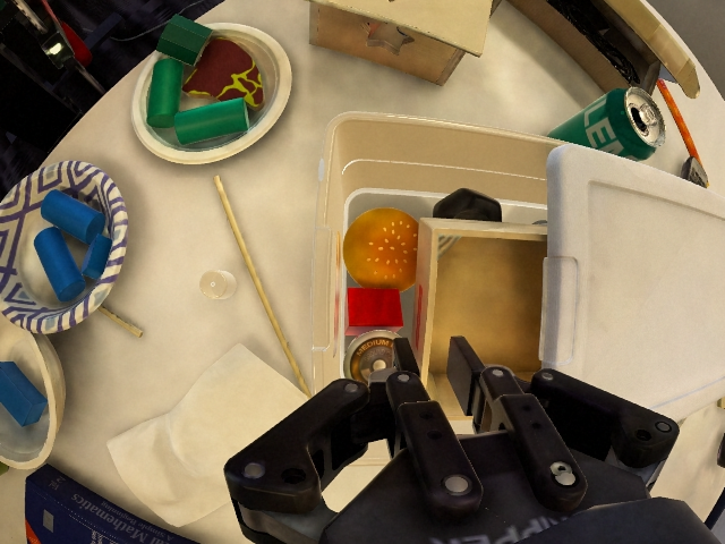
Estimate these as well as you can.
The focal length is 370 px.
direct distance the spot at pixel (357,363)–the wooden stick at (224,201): 6.6 inches
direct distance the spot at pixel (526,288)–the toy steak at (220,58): 13.1 inches
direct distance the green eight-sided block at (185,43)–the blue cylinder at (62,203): 6.8 inches
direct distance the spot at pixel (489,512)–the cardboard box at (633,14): 17.7 inches
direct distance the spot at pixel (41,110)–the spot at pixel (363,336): 18.6 inches
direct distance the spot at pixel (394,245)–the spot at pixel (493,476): 8.6 inches
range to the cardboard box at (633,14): 9.6 inches
